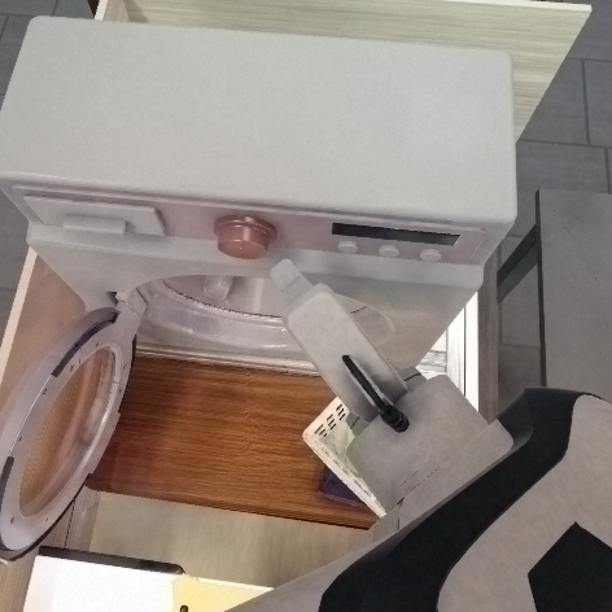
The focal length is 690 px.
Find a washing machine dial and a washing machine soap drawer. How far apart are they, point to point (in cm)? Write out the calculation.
Washing machine dial: pixel (245, 234), depth ≈ 50.4 cm
Washing machine soap drawer: pixel (92, 219), depth ≈ 53.0 cm
Gap across the image ≈ 11.9 cm
Depth gap = 53.0 − 50.4 = 2.6 cm
Distance = √(gap across the image² + depth gap²) = √(11.9² + 2.6²) = 12.2 cm
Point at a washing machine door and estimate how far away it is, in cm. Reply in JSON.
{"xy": [87, 392], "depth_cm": 69.2}
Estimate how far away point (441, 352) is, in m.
0.87
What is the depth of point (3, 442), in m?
0.55
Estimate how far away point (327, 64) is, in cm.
52.1
